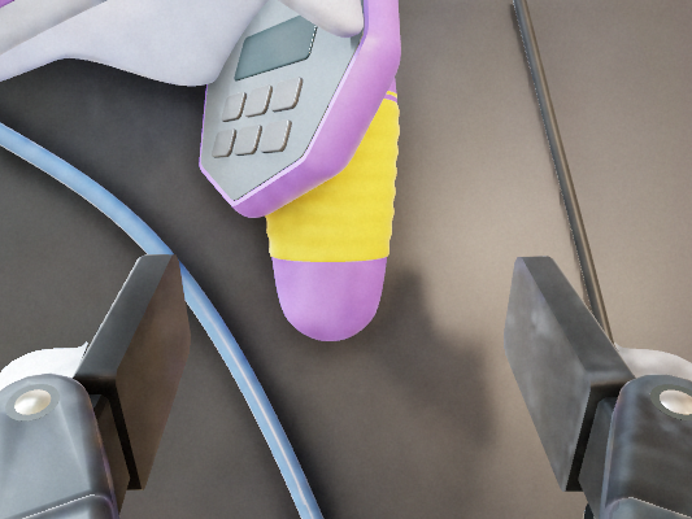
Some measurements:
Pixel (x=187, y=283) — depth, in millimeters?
166mm.
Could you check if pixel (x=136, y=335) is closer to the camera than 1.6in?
No.
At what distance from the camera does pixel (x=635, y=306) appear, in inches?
6.8in.
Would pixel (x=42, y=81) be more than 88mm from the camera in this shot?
Yes.
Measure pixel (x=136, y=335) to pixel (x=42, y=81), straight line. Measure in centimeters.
12.2cm.
